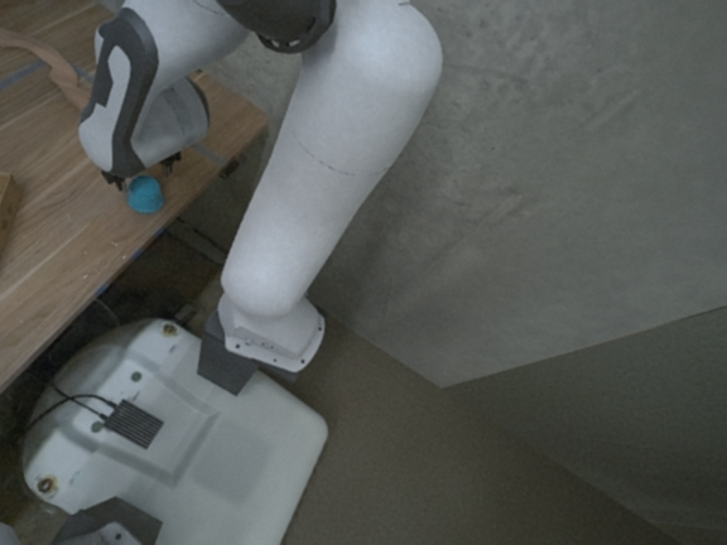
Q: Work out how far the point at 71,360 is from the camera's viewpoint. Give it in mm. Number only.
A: 1065
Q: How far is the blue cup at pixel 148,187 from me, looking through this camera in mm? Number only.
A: 792
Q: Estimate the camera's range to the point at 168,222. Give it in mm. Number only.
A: 833
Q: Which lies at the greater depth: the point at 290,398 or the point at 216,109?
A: point at 290,398
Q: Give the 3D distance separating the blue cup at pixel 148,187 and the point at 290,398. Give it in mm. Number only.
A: 772
